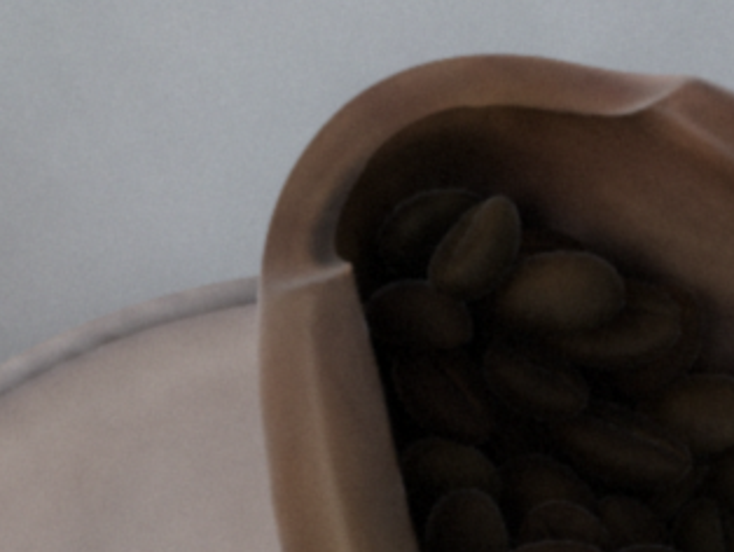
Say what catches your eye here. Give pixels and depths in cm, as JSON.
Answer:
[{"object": "coffee beans", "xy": [625, 335], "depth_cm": 13.0}]

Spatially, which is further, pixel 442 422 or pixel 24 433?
pixel 24 433

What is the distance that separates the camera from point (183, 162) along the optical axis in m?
0.230

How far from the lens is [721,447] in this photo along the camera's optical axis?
13.0 centimetres

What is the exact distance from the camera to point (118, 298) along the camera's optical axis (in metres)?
0.228

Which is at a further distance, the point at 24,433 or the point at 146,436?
the point at 146,436

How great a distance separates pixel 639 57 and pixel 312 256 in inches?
5.12

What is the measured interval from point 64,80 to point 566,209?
11.0 centimetres

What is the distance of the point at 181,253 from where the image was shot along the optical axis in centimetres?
23.0

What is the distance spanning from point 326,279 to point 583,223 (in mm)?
32

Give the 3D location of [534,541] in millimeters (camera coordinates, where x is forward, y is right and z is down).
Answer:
(124, 13, 21)

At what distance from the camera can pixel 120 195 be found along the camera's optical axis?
0.750 ft

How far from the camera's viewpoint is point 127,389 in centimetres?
18.6

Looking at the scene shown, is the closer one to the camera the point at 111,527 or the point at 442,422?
the point at 442,422

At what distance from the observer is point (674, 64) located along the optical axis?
0.243m

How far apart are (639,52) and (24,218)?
0.096 metres

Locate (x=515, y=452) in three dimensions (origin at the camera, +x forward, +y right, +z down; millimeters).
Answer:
(132, 12, 15)

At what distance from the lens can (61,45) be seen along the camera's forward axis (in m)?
0.228
